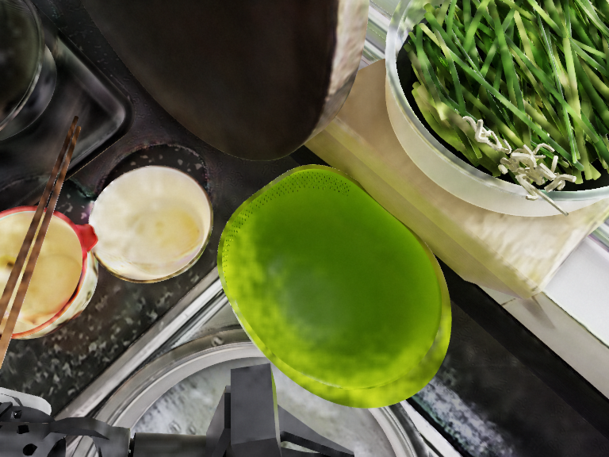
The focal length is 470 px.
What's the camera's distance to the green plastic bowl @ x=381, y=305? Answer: 48.2 centimeters.
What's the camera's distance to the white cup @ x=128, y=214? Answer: 50.3 centimeters.
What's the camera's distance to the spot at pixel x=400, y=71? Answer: 37.7 centimeters.
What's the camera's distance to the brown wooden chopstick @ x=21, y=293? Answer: 42.2 centimeters.
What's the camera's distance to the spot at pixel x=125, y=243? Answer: 50.0 centimeters.
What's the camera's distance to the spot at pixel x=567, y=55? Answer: 33.1 centimeters.
